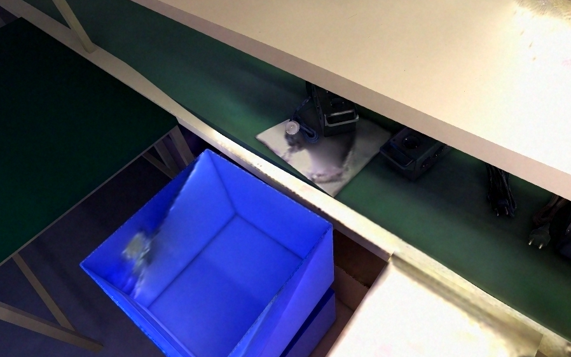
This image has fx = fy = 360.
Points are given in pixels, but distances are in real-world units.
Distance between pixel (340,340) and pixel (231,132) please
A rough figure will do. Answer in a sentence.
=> They're about 0.67 m apart.
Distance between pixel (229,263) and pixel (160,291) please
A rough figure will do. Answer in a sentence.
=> They're about 0.25 m apart.
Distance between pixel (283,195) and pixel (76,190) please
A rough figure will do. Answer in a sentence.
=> They're about 0.61 m apart.
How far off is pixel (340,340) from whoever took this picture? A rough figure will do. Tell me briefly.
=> About 0.71 m.
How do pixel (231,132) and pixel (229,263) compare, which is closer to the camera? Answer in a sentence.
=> Pixel (231,132) is in front.
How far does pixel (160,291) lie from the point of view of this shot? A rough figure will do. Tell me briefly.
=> Maybe 1.25 m.
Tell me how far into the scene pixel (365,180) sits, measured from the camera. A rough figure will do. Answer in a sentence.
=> It's 0.94 m away.
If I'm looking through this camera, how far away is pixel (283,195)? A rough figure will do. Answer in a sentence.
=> The depth is 0.97 m.
